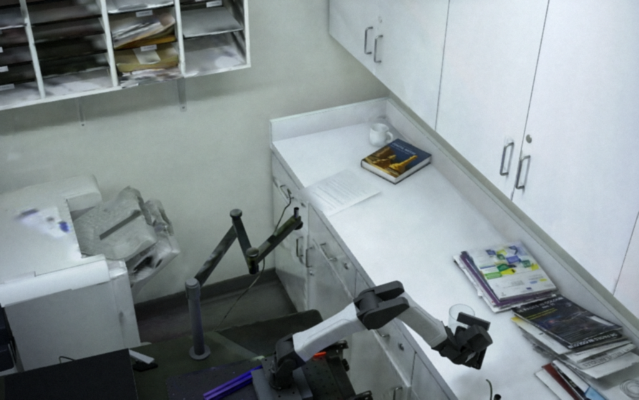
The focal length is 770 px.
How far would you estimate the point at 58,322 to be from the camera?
259.7 cm

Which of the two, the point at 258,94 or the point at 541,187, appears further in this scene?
the point at 258,94

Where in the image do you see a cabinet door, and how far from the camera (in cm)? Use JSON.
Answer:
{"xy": [473, 99], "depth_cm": 235.0}

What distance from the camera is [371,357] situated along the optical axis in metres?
2.87

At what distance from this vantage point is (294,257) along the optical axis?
3.51 metres

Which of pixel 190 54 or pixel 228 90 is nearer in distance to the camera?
pixel 190 54

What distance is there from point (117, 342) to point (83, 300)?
247 mm

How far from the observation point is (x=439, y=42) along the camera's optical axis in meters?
2.46

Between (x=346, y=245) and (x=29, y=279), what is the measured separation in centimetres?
110.8

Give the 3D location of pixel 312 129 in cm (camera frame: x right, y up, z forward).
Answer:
(-3.0, 32.1, 352.8)

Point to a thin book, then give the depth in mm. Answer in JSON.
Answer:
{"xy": [505, 279], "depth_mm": 2652}

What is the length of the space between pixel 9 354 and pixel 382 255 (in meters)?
1.33

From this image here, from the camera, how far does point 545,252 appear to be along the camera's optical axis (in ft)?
8.85

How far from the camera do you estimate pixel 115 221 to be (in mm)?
2824

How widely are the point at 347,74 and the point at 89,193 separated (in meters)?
1.26

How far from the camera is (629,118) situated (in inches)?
69.26

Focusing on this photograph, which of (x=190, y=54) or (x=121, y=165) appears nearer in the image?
(x=190, y=54)

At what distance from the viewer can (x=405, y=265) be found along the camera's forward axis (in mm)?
2776

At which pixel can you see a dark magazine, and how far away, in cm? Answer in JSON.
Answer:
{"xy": [542, 314], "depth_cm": 253.4}

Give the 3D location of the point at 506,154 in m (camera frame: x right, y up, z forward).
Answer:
(0.545, 0.134, 2.250)
